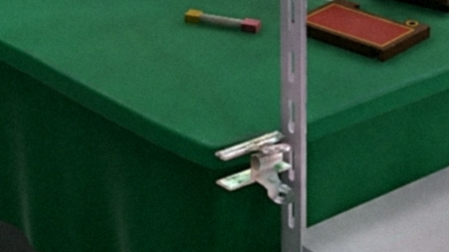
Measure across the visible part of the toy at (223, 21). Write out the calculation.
True size ≈ 8.6 cm
Opposite edges: (184, 15), (261, 27)
Size in pixels = √((261 − 184)² + (27 − 15)²) = 78 px
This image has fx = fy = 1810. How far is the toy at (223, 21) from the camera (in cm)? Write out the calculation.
Depth = focal length × true size ÷ size in pixels = 1810 × 8.6 ÷ 78 = 199.6 cm
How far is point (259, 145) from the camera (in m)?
1.705
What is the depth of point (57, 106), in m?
1.880
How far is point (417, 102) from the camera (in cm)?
188.2
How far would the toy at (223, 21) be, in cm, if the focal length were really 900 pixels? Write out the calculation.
Depth = focal length × true size ÷ size in pixels = 900 × 8.6 ÷ 78 = 99.2 cm
